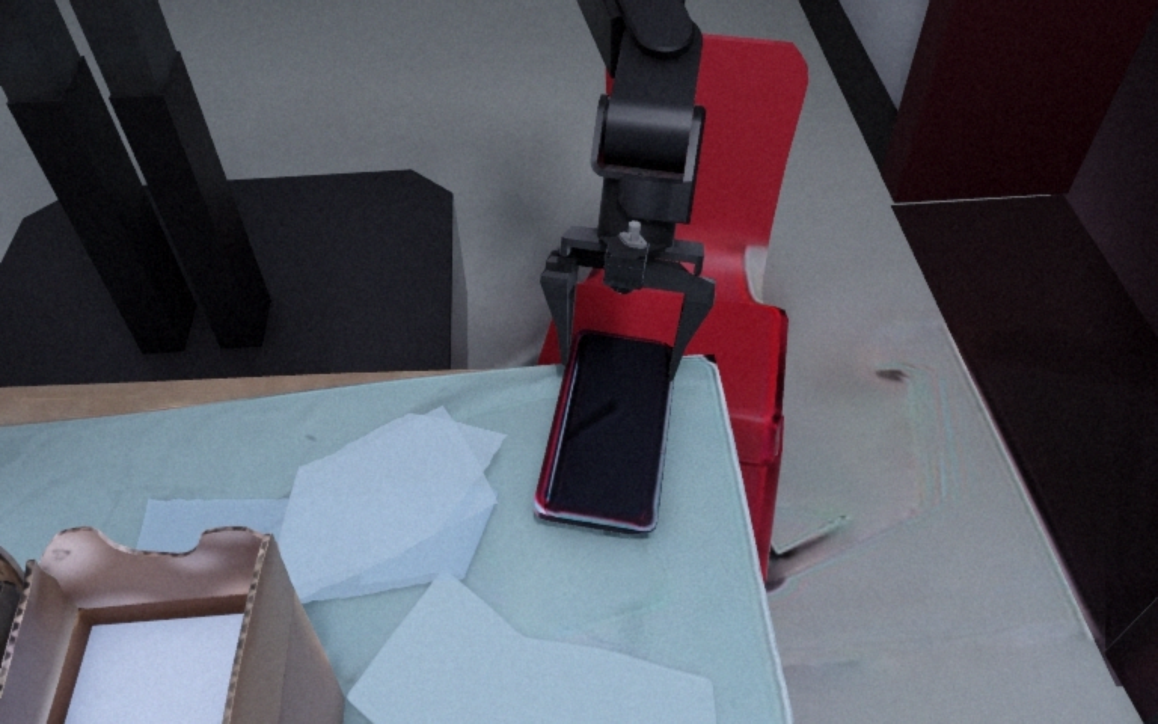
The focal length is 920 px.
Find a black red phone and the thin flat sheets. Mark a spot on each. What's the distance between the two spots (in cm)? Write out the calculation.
Black red phone: pixel (593, 426), depth ≈ 67.3 cm
Thin flat sheets: pixel (422, 486), depth ≈ 61.5 cm
Gap in the image plane ≈ 12.0 cm
Depth gap = 67.3 − 61.5 = 5.8 cm
Straight-line distance = √(gap in the image plane² + depth gap²) = √(12.0² + 5.8²) = 13.3 cm
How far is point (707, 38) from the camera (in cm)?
102.2
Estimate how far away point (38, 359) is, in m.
1.122
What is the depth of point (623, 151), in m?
0.639
